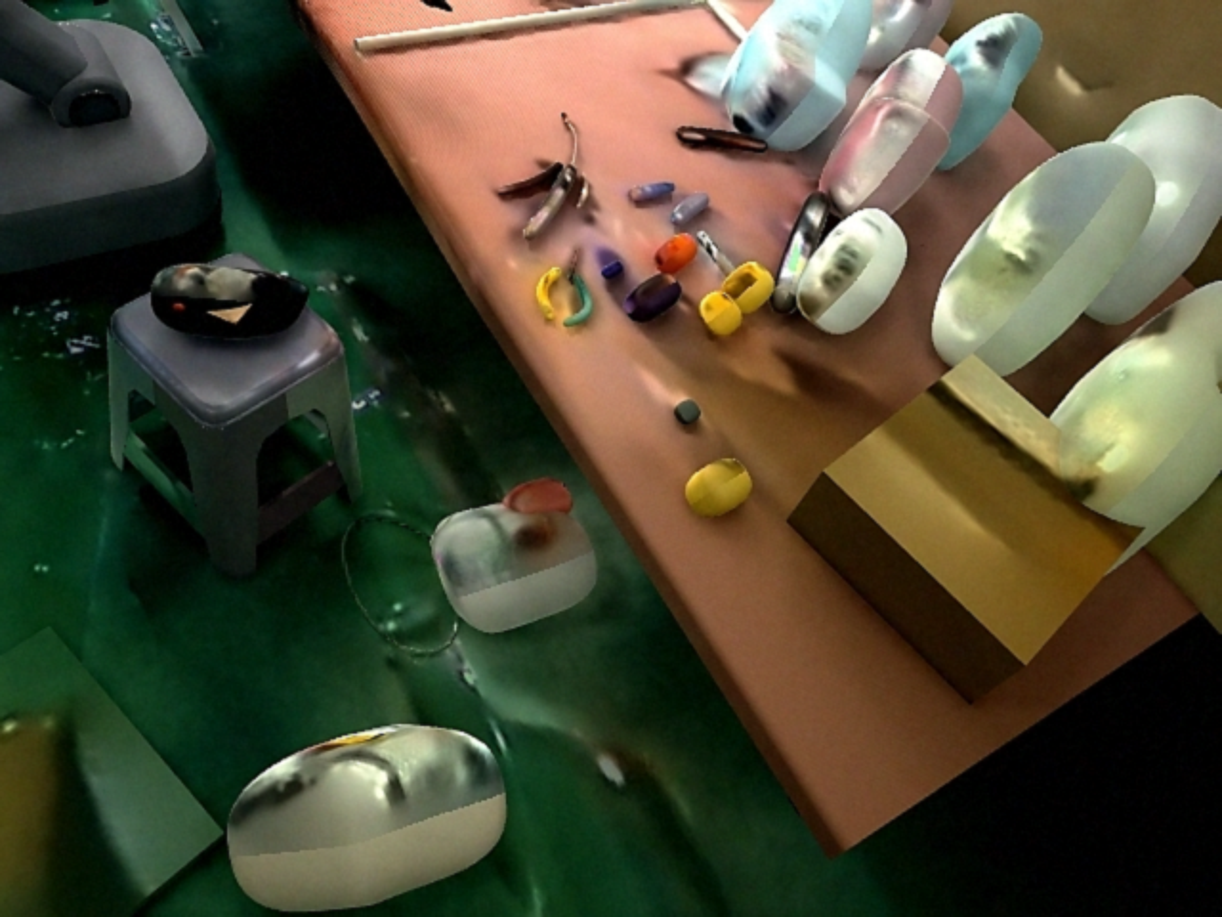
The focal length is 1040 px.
(1) What's the carton at (x=974, y=461)'s width, in feet? Round it.
Solution: 1 foot
(2) Distance of the tall pale bag at (x=1054, y=207) from the lens, in feet? Round it.
Solution: 5 feet
